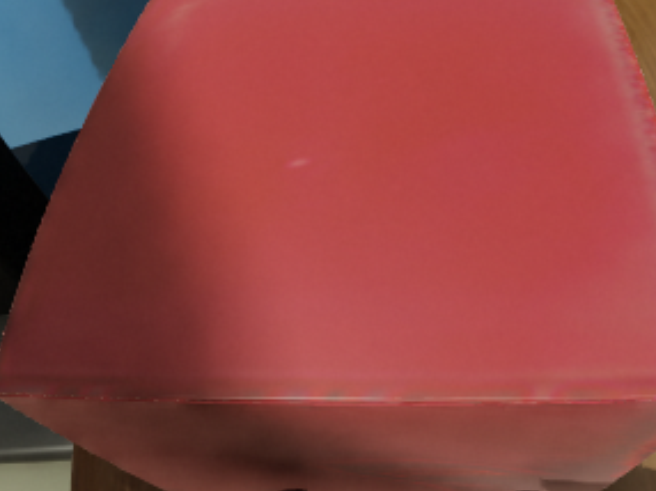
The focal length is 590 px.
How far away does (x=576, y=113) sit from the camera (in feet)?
0.312

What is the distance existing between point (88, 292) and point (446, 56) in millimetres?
75

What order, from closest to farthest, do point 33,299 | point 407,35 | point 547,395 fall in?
point 547,395 < point 33,299 < point 407,35

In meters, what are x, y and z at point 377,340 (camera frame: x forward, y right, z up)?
(0.076, 0.006, -0.012)

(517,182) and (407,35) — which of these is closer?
(517,182)

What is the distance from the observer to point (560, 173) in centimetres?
8.8

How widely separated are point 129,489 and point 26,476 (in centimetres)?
72.0

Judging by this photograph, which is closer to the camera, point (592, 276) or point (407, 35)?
point (592, 276)

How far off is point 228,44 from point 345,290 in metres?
0.066

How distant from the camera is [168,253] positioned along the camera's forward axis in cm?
9.0

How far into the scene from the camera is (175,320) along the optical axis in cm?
8.3

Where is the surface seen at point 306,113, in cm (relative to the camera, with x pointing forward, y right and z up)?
(10.3, -0.4, 2.3)

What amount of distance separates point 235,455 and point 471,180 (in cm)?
6.2

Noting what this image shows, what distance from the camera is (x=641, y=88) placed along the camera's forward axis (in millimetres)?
98

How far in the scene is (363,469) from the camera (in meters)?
0.103

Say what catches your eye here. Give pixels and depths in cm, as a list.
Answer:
- red box (283, 196): 9.2 cm

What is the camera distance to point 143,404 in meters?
0.079

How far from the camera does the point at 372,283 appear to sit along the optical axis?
8.1cm
